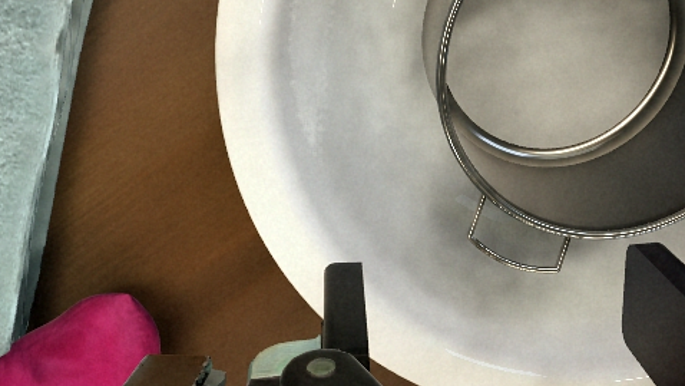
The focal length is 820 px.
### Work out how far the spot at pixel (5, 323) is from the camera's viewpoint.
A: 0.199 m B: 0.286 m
B

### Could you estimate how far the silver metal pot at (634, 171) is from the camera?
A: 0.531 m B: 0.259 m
B

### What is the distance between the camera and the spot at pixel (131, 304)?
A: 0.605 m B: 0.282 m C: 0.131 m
B

